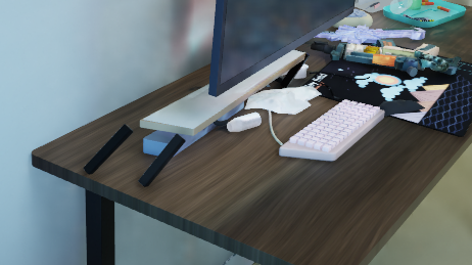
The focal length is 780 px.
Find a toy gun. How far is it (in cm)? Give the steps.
Location: (388, 50)
Edges: (310, 48), (458, 63)
Span in pixels = √((458 - 310)² + (63 - 48)²) = 149 px
True span ≈ 35.8 cm
Depth = focal length · true span / span in pixels = 780 · 35.8 / 149 = 187.4 cm
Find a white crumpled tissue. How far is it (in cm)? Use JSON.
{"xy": [272, 97], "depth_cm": 163.8}
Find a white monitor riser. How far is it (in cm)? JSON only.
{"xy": [207, 107], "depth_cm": 142.3}
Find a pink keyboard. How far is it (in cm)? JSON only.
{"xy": [325, 139], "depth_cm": 146.3}
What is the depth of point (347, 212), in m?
1.278
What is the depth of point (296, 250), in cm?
117.1
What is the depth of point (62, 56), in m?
1.429
